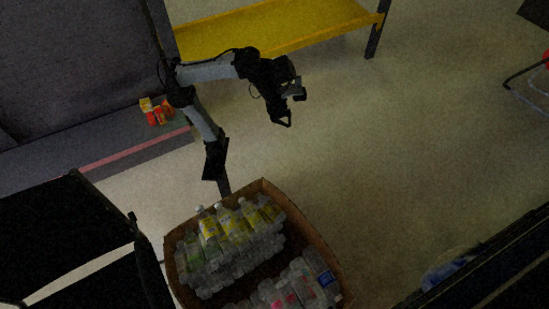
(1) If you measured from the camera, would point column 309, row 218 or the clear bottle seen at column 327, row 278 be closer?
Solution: Of point column 309, row 218 and the clear bottle seen at column 327, row 278, nearest the camera position is the clear bottle seen at column 327, row 278.
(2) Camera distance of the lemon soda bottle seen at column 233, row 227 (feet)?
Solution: The camera depth at the lemon soda bottle seen at column 233, row 227 is 3.8 feet.
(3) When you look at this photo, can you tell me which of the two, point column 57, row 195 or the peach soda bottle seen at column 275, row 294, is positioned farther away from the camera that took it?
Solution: Seen from the camera, of point column 57, row 195 and the peach soda bottle seen at column 275, row 294 the further one is the peach soda bottle seen at column 275, row 294.
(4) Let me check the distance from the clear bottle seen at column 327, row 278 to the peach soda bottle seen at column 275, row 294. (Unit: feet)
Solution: A straight line from the clear bottle seen at column 327, row 278 to the peach soda bottle seen at column 275, row 294 would be 0.8 feet long.
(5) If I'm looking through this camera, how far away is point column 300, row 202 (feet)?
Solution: The z-distance from the camera to point column 300, row 202 is 5.8 feet.
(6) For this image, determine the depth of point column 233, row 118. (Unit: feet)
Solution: Point column 233, row 118 sits 6.9 feet from the camera.
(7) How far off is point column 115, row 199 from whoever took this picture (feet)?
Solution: From the lens, point column 115, row 199 is about 5.8 feet away.
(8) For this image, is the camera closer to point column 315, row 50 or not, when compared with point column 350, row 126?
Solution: no
